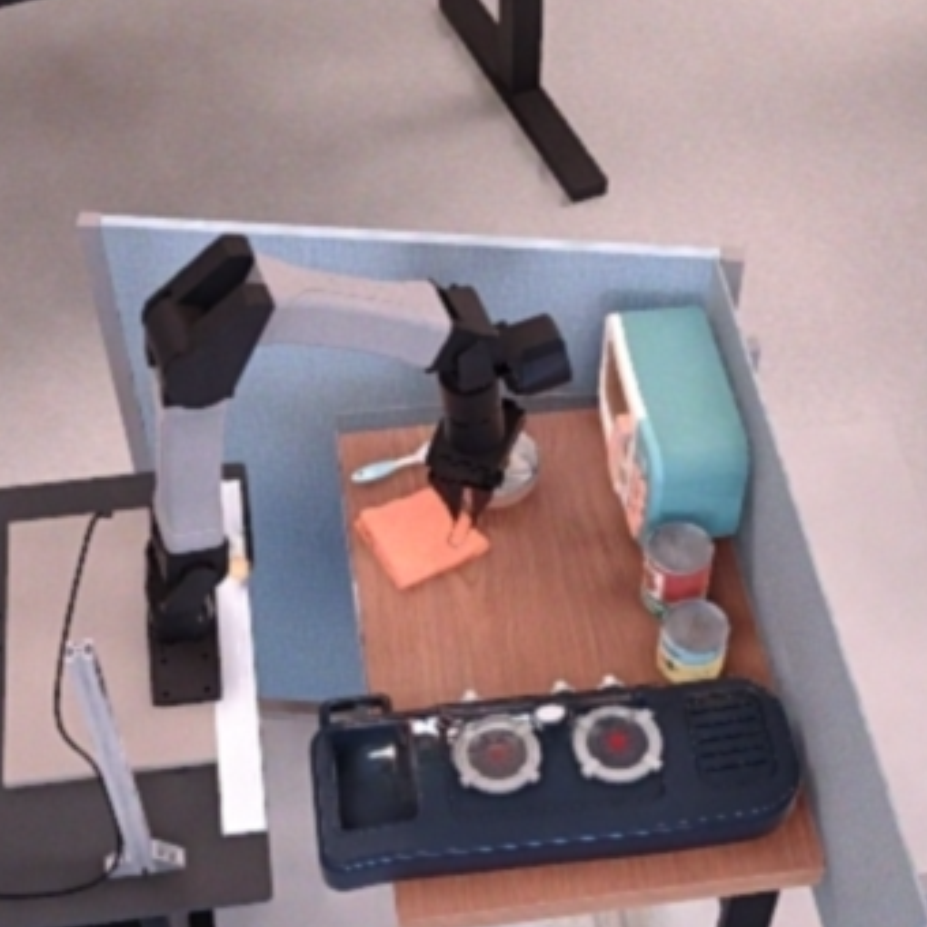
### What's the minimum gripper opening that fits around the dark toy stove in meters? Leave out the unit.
0.16

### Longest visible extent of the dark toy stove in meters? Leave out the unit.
0.45

